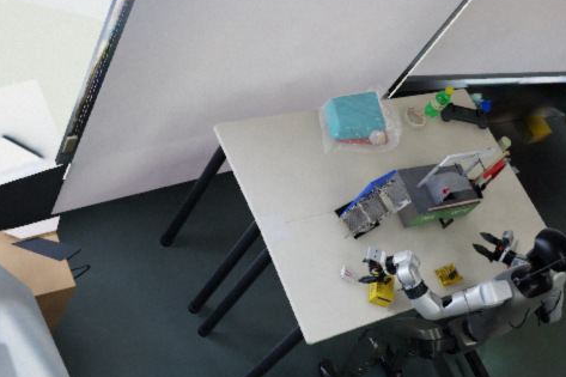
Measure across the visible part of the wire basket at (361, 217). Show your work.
Actual size ≈ 24.1 cm
Edge pixels: (344, 228), (403, 187)
Size in pixels = √((403 - 344)² + (228 - 187)²) = 72 px
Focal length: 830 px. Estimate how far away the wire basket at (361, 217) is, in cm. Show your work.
Depth = focal length × actual size / size in pixels = 830 × 24.1 / 72 = 277.8 cm
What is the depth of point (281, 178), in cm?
277.2
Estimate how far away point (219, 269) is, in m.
2.966
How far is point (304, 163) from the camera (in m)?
2.854
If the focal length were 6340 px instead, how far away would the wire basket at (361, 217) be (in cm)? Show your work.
Depth = focal length × actual size / size in pixels = 6340 × 24.1 / 72 = 2122.1 cm
